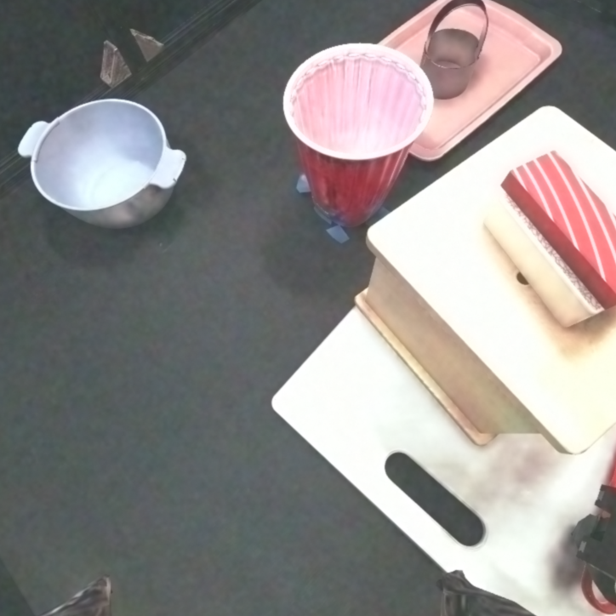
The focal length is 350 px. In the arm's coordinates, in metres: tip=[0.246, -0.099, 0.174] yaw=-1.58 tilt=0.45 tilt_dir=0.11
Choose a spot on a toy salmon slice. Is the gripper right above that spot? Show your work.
Toy salmon slice: at (573, 211)
Going straight down, the gripper lands at: (315, 473)
Offset right in the image: about 0.122 m
Offset up in the image: about 0.125 m
Image right, in the arm's axes = (cos(yaw), sin(yaw)) = (cos(-1.58), sin(-1.58)) = (-0.009, -1.000)
Image up, in the arm's axes = (-sin(yaw), cos(yaw)) = (1.000, -0.009)
Move = offset right * image right + offset up * image up = 0.122 * (-0.009, -1.000) + 0.125 * (1.000, -0.009) = (0.124, -0.123) m
Target = tip + move = (0.246, -0.099) + (0.124, -0.123) = (0.370, -0.222) m
Length of the move = sqrt(0.124^2 + (-0.123)^2) = 0.175 m
Lined up (within 0.02 m)? 0.175 >= 0.02, so no
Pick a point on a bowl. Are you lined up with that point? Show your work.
Bowl: at (112, 142)
Going straight down, the gripper lands at: (315, 473)
Offset right in the image: about -0.205 m
Offset up in the image: about 0.311 m
Image right, in the arm's axes = (cos(yaw), sin(yaw)) = (cos(-1.58), sin(-1.58)) = (-0.009, -1.000)
Image up, in the arm's axes = (-sin(yaw), cos(yaw)) = (1.000, -0.009)
Move = offset right * image right + offset up * image up = -0.205 * (-0.009, -1.000) + 0.311 * (1.000, -0.009) = (0.313, 0.202) m
Target = tip + move = (0.246, -0.099) + (0.313, 0.202) = (0.559, 0.103) m
Length of the move = sqrt(0.313^2 + 0.202^2) = 0.373 m
Lined up (within 0.02 m)? 0.373 >= 0.02, so no
